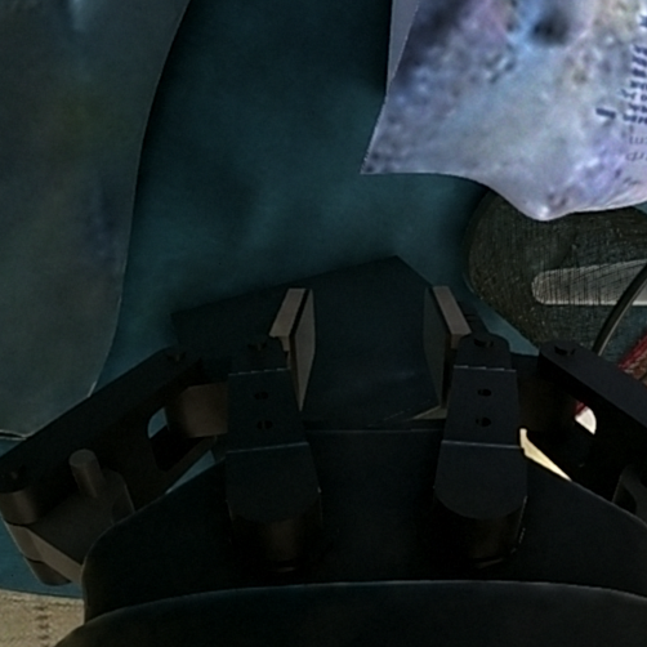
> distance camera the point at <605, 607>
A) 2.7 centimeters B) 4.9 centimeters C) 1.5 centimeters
A)
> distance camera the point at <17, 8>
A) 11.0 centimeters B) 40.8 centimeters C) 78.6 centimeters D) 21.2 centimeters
A)
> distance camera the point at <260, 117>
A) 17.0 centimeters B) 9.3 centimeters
A)
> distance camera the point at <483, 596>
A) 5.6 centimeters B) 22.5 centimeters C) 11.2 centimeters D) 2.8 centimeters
D)
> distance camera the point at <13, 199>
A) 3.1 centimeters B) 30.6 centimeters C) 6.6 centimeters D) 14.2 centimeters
D)
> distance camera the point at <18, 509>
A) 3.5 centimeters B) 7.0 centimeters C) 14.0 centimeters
B)
